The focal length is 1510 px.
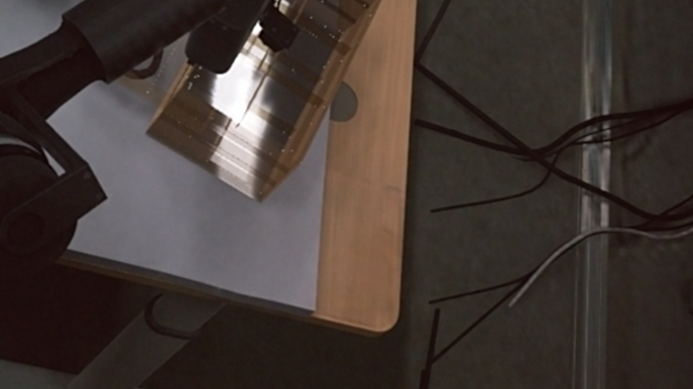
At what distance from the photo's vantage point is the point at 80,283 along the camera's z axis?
201.6 cm

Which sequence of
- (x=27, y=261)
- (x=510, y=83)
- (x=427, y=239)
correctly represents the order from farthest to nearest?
(x=510, y=83), (x=427, y=239), (x=27, y=261)

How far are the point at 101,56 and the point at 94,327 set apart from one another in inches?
39.19

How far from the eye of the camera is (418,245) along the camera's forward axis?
7.459ft

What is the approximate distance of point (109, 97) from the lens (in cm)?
145.6

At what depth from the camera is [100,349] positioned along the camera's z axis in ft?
6.539

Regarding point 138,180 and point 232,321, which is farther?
point 232,321

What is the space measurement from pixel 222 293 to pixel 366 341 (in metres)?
0.754

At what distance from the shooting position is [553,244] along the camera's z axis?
2.385 meters

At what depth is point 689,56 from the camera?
2.677 m

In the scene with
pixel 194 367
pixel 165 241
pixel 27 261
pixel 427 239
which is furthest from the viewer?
pixel 427 239

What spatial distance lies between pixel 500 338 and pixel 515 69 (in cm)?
47.8

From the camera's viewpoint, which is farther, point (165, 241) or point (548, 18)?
point (548, 18)

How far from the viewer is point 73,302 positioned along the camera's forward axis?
6.567 feet

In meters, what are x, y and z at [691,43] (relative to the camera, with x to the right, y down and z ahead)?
(0.614, -0.268, 2.692)

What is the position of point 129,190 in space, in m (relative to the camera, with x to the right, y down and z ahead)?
(-0.204, -0.003, 1.427)

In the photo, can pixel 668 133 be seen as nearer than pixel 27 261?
No

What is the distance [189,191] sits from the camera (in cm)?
145.4

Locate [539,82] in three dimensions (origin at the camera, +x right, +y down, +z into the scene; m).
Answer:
(0.319, -0.186, 2.502)

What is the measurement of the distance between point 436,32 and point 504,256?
0.388m

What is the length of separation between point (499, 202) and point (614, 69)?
38.2 cm

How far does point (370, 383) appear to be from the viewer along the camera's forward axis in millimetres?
2148

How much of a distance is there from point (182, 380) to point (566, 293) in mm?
660
